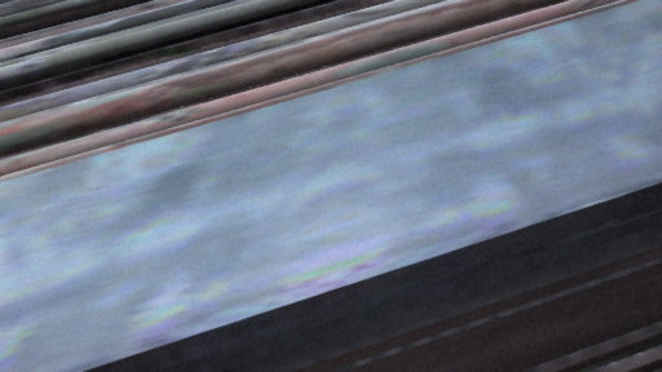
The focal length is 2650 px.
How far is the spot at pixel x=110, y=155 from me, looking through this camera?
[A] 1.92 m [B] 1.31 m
[B]

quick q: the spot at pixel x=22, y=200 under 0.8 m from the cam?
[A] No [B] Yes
[A]

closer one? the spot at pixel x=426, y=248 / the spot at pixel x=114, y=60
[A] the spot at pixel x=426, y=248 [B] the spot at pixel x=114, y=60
[A]

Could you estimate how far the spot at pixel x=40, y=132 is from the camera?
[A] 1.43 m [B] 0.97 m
[A]

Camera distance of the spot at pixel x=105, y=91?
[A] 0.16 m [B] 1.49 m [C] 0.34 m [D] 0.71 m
[B]

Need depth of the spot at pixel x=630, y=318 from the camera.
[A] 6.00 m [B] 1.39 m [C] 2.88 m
[B]

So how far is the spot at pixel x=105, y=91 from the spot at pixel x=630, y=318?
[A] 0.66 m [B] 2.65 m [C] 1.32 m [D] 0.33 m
[D]

